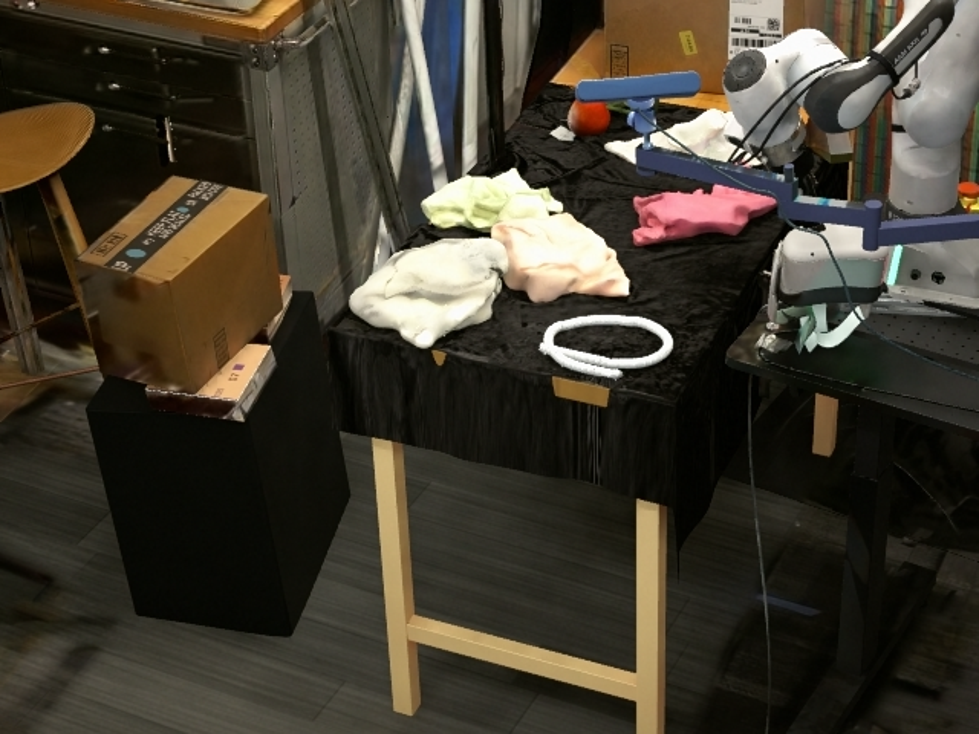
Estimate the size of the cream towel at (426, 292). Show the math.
Actual size ≈ 25.5 cm
Opposite edges: (367, 321), (507, 255)
Size in the image = √((507 − 367)² + (321 − 255)²) = 155 px
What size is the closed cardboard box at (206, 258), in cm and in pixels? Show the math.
Actual size ≈ 44.1 cm
Opposite edges: (97, 361), (270, 199)
Size in the image = √((270 − 97)² + (361 − 199)²) = 237 px
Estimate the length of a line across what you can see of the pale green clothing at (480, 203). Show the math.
Actual size ≈ 22.5 cm
Opposite edges: (423, 213), (549, 192)
Size in the image = √((549 − 423)² + (213 − 192)²) = 128 px
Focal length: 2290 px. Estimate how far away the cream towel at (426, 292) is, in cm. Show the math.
Depth = focal length × actual size / size in the image = 2290 × 25.5 / 155 = 376.7 cm
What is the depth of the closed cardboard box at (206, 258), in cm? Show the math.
Depth = focal length × actual size / size in the image = 2290 × 44.1 / 237 = 426.1 cm
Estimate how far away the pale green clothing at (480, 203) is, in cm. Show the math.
Depth = focal length × actual size / size in the image = 2290 × 22.5 / 128 = 402.5 cm
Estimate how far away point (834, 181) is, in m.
4.247
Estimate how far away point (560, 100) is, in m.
4.420
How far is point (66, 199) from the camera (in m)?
4.576
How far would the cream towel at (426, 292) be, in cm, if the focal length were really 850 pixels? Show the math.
Depth = focal length × actual size / size in the image = 850 × 25.5 / 155 = 139.8 cm
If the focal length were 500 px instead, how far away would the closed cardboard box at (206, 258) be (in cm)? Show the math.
Depth = focal length × actual size / size in the image = 500 × 44.1 / 237 = 93.0 cm
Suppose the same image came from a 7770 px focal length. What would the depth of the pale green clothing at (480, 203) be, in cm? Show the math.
Depth = focal length × actual size / size in the image = 7770 × 22.5 / 128 = 1365.8 cm
